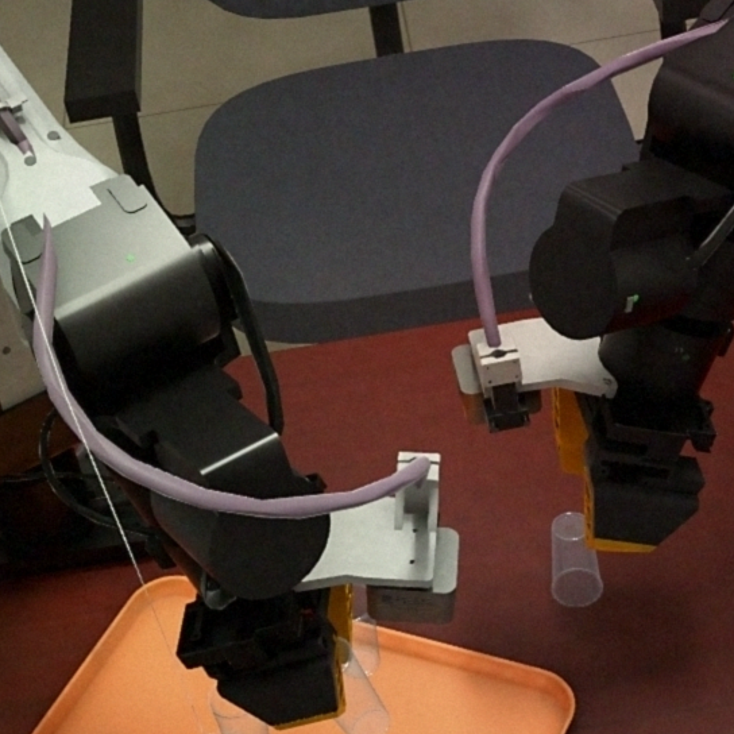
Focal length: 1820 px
### In terms of depth, which comes first from the camera: the spot at pixel (178, 436) or the spot at pixel (723, 541)? Return JSON.
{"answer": "spot at pixel (178, 436)"}

### Which is nearer in depth, the clear cup at (587, 584) or the spot at pixel (449, 93)? Return JSON.
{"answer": "clear cup at (587, 584)"}

### How far apart, point to point, are the spot at pixel (449, 93) and the clear cup at (587, 584)? Report lengths in mm. Return JSON.
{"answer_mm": 1070}

### Which of the spot at pixel (294, 300) or the spot at pixel (530, 694) is the shorter distance from the camera? Return JSON.
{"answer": "spot at pixel (530, 694)"}

### distance from camera to the spot at pixel (244, 390)? Report lengths in mm. Return JSON.
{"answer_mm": 1313}

### Give me the range from the camera to the spot at pixel (115, 356). Report lengths in mm. Return JSON.
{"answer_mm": 765}

### How far is the spot at pixel (244, 390) from the spot at pixel (723, 541)? Report lengths in mm. Return JSON.
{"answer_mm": 369}

### Straight-line distance, the spot at pixel (115, 356) to the spot at pixel (178, 436)? Report lengths in mm. Return JSON.
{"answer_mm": 45}

